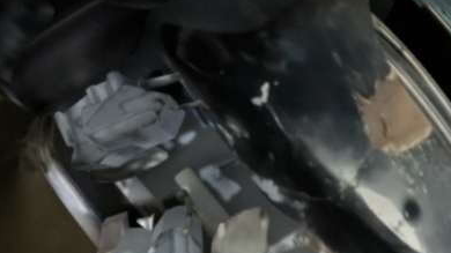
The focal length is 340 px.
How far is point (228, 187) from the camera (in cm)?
30.4
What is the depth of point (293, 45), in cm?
20.7
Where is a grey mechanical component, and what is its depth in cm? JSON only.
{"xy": [108, 127], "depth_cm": 22.4}
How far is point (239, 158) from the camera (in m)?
0.306
